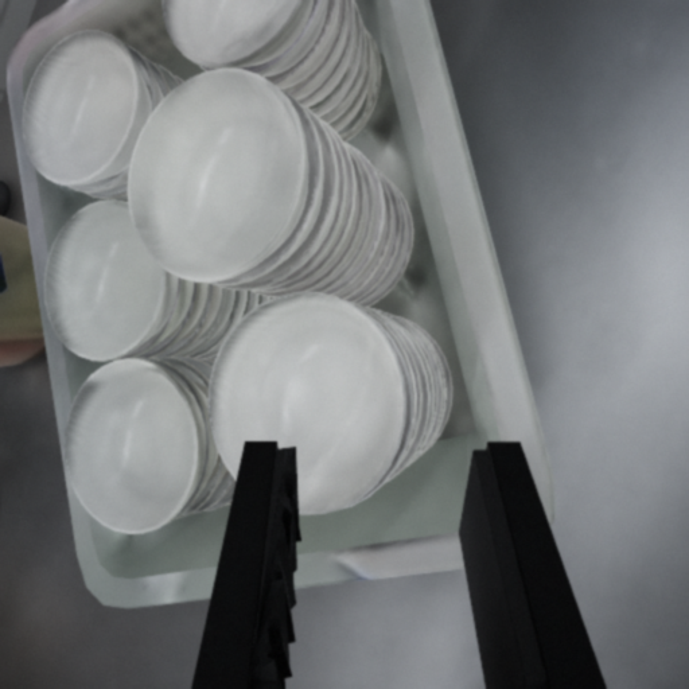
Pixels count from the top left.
Horizontally, the surface at (125, 455) is offset from the gripper to the left.
To be level with the surface at (125, 455), the gripper must still advance 11.5 cm.
Along where the gripper points, the separation between its tips and the surface at (58, 147) is 22.8 cm.
The axial distance from the jaws to the surface at (156, 22) is 28.7 cm.
The side-to-side move that centers the gripper on the surface at (156, 22) is 10.9 cm to the left.
The surface at (58, 147) is positioned to the gripper's left.
